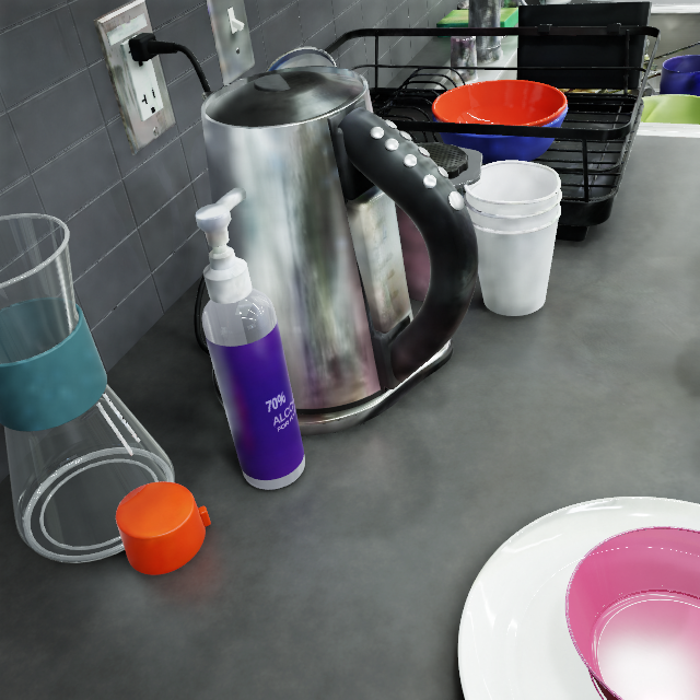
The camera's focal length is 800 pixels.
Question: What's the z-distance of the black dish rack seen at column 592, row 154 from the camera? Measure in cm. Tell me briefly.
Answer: Looks like 88.8 centimeters.

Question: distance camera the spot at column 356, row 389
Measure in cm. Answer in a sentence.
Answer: Its depth is about 60.0 centimeters.

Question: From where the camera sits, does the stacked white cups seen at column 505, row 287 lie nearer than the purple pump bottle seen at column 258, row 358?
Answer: No.

